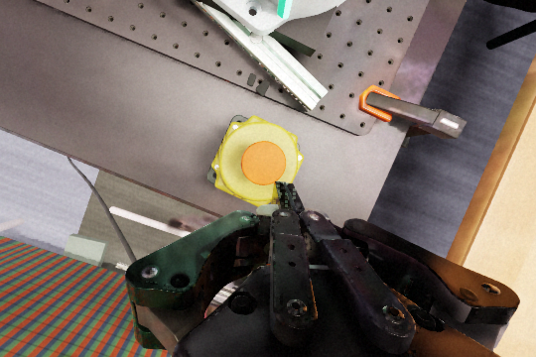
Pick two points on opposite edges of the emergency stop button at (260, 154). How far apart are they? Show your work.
Actual span ≈ 8.0 cm
Opposite edges: (240, 199), (274, 124)
Apparent span = √((274 - 240)² + (199 - 124)²) = 82 px
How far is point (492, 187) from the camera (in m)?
0.332
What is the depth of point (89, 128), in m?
0.329
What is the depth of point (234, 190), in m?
0.273
